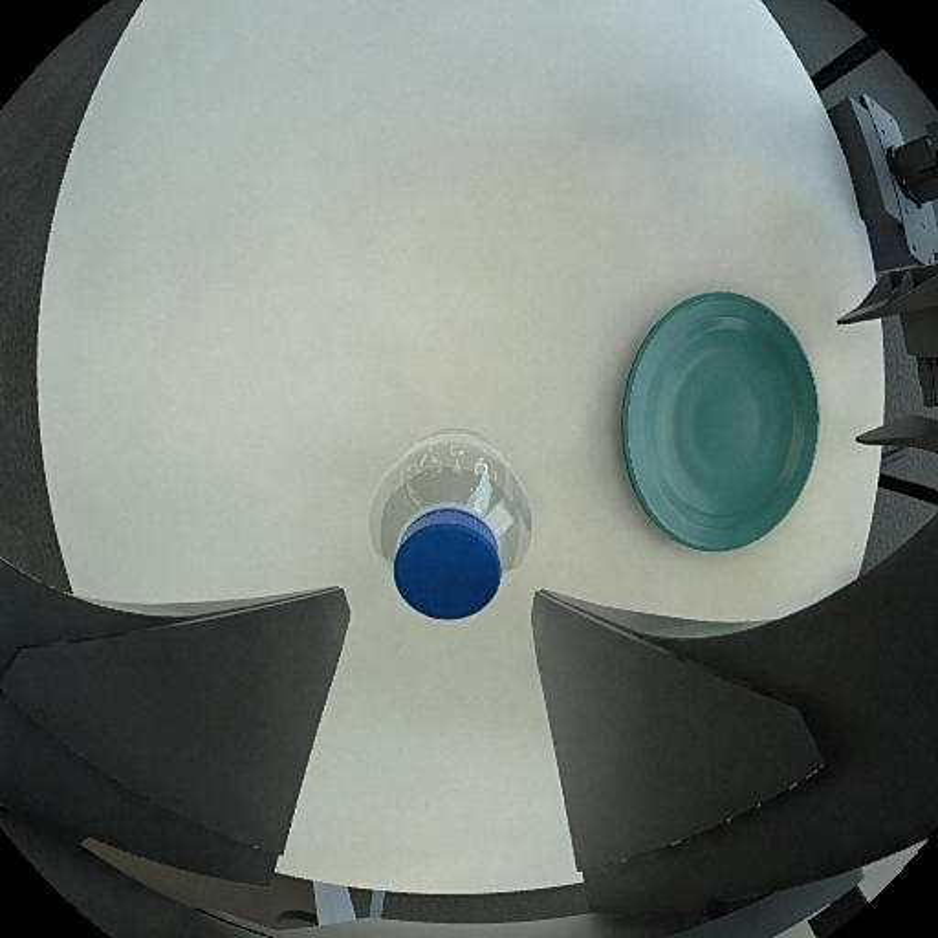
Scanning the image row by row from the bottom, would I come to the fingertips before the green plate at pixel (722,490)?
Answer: yes
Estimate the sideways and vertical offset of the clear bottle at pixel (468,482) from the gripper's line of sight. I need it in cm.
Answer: 0.8 to the right, 1.5 up
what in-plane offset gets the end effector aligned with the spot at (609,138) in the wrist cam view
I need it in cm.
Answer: 10.2 to the right, 17.3 up
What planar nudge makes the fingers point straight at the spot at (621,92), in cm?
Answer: 11.9 to the right, 22.1 up
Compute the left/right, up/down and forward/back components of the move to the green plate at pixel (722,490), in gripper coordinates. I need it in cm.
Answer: 17.9 to the right, 5.0 down, 12.5 forward
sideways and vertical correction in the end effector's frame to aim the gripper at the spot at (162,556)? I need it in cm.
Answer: 22.8 to the left, 9.9 down
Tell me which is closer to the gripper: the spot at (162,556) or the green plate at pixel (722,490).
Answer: green plate at pixel (722,490)
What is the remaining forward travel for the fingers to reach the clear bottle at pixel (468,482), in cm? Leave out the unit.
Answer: 3.7
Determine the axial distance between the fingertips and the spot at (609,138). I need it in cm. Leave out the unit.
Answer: 21.3
